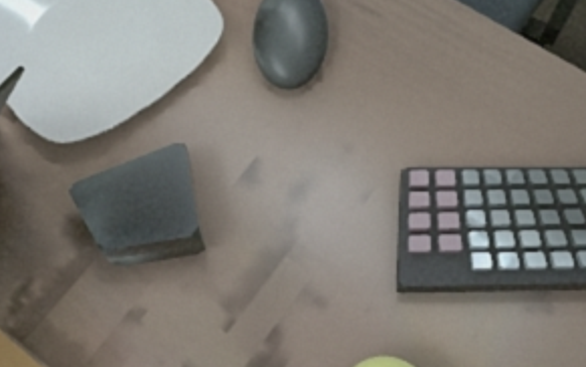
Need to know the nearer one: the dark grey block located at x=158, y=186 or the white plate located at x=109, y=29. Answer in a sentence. It looks like the dark grey block is nearer.
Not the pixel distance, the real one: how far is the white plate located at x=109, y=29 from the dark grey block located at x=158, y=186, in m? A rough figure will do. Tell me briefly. Estimated: 0.20m.
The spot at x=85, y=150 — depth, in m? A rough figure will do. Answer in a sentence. The depth is 0.60m.
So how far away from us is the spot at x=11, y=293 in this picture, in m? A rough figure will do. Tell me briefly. About 0.54m from the camera.
